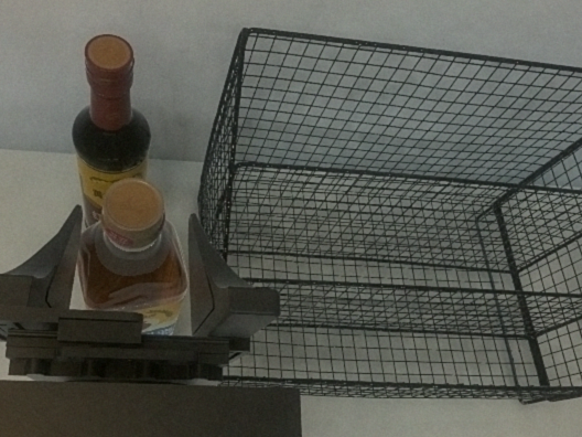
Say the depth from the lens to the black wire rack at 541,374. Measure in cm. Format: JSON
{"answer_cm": 54.9}
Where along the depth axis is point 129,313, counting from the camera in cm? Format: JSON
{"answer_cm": 16.8}
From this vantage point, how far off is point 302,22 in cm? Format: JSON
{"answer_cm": 44.7}
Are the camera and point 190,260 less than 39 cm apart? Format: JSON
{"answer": true}
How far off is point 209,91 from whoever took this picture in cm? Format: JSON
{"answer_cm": 50.0}
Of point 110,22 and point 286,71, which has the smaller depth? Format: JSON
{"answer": "point 110,22"}
